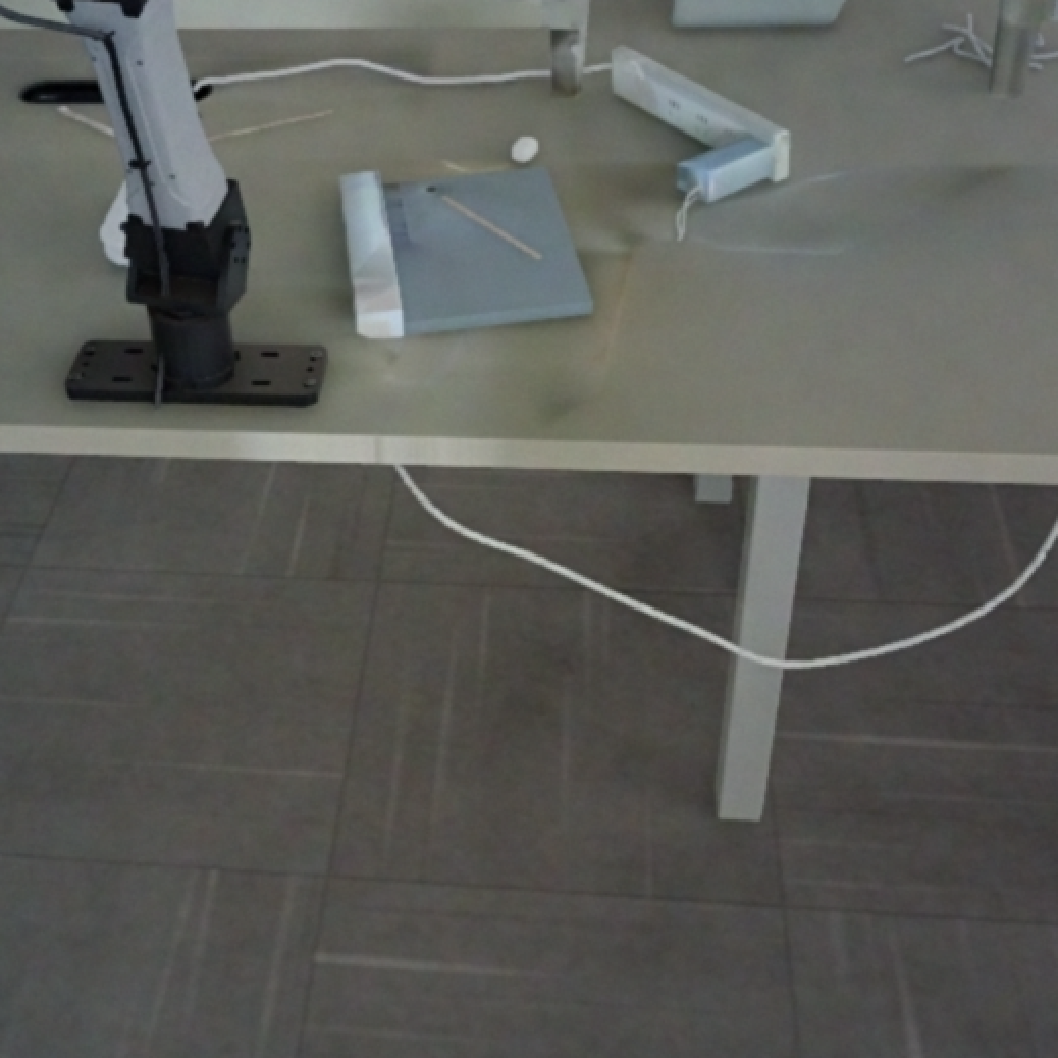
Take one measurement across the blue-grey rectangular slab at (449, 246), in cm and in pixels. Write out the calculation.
Real span ~ 19.5 cm
Edges: (348, 258), (568, 232)
Apparent span = sqrt((568 - 348)**2 + (258 - 232)**2) = 222 px
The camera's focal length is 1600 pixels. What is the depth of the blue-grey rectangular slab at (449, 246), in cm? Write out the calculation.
Distance from the camera = focal length * real span / apparent span = 1600 * 19.5 / 222 = 140.5 cm
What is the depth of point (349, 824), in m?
1.865
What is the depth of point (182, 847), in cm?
185.3
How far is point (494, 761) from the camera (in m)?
1.930
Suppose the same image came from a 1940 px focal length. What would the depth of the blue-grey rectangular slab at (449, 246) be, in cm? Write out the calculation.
Distance from the camera = focal length * real span / apparent span = 1940 * 19.5 / 222 = 170.4 cm
